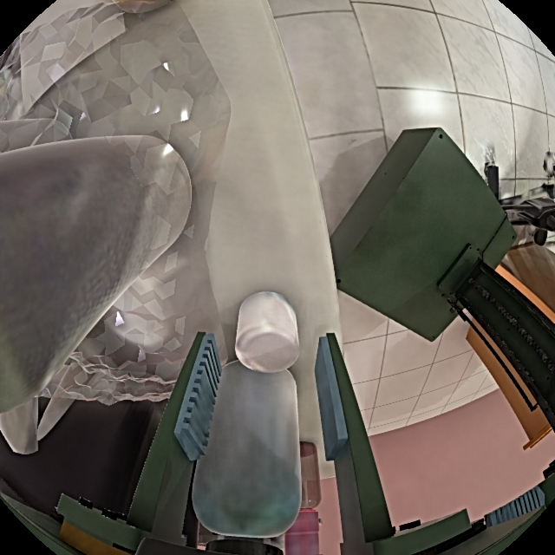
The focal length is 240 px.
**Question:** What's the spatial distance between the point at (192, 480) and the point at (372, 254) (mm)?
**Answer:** Around 592 mm

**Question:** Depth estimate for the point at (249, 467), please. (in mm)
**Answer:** Around 85 mm

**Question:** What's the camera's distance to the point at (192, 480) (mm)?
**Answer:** Around 162 mm

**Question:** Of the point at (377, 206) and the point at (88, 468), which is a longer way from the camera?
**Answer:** The point at (377, 206)

